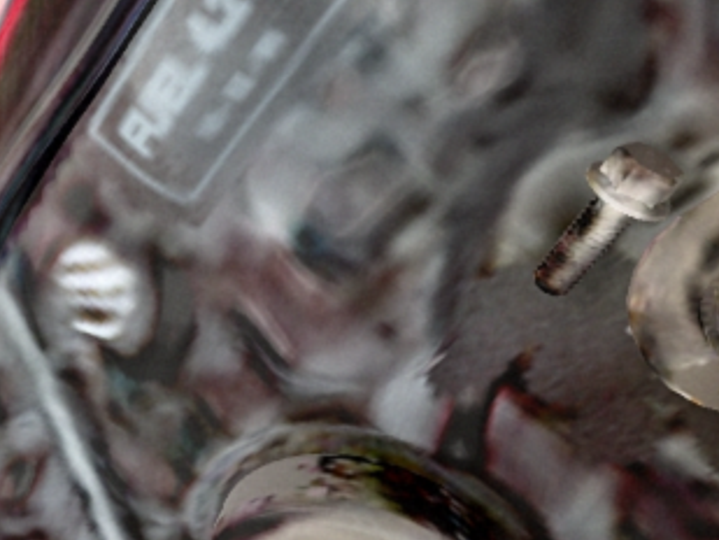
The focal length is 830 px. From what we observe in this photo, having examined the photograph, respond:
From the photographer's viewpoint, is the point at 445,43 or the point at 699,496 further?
the point at 699,496

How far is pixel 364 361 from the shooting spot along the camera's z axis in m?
0.163

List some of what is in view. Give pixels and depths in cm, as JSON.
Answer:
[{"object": "bolt", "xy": [594, 229], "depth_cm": 14.7}]

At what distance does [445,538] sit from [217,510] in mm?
54

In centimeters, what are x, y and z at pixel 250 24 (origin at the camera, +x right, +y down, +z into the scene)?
(-1.8, -4.0, 13.3)

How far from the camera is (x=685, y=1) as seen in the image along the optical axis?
14.0 centimetres

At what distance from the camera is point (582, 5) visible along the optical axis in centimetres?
13.4

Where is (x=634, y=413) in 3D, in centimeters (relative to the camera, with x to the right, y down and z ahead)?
(5.1, 2.7, 17.7)

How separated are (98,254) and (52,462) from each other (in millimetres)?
65

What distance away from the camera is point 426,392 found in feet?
0.577

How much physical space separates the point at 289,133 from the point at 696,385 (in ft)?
0.283

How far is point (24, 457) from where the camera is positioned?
0.626 ft

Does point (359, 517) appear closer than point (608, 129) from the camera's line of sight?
No

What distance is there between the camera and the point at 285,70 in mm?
139

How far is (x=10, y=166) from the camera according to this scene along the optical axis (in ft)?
0.516

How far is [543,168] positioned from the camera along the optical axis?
0.496 feet

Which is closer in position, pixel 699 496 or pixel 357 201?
pixel 357 201

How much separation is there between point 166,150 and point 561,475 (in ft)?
0.337
